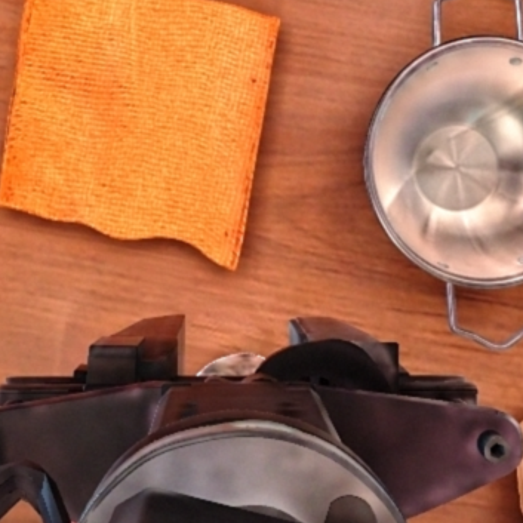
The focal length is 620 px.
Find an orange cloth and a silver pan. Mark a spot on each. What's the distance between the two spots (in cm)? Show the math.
Orange cloth: at (120, 95), depth ≈ 25.7 cm
Silver pan: at (485, 145), depth ≈ 27.4 cm
Gap in the image plane ≈ 15.9 cm
Depth gap = 27.4 − 25.7 = 1.7 cm
Total distance = √(gap in the image plane² + depth gap²) = √(15.9² + 1.7²) = 16.0 cm
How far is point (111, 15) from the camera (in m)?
0.26
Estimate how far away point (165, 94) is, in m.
0.26
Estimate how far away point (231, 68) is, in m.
0.26
